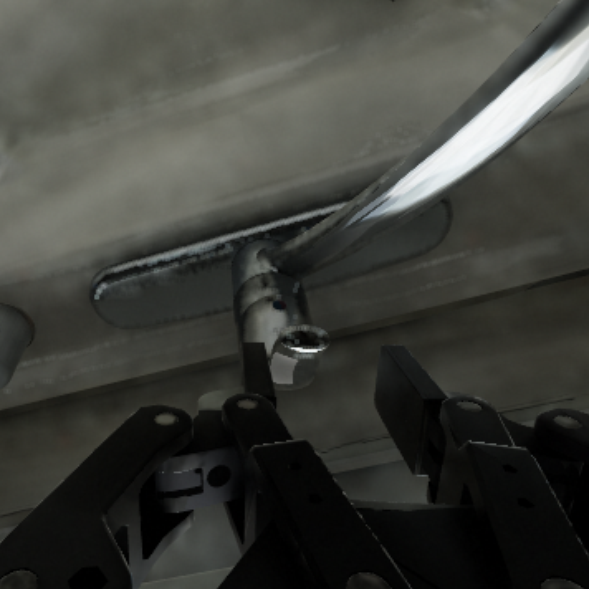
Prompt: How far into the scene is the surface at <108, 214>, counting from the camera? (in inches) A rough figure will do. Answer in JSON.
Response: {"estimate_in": 15}

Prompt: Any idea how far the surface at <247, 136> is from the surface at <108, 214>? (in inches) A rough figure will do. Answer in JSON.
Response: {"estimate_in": 5}

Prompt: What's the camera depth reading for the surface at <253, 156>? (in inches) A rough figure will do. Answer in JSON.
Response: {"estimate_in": 16}

